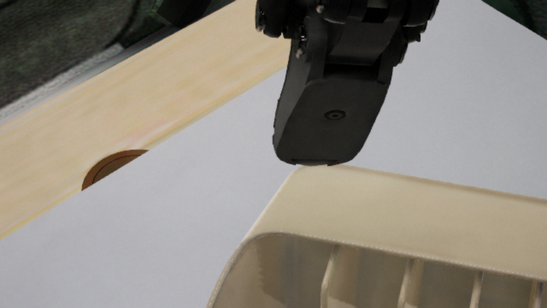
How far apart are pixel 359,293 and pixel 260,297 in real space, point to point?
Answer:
5.3 cm
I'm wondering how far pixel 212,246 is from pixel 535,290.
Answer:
22.3 cm
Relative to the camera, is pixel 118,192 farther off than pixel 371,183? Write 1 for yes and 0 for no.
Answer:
1
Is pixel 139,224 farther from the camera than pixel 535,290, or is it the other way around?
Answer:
pixel 139,224
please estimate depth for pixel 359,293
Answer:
51.1 cm
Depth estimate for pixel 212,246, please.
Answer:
60.3 cm
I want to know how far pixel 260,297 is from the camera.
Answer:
47.9 cm
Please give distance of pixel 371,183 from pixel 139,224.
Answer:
19.5 cm
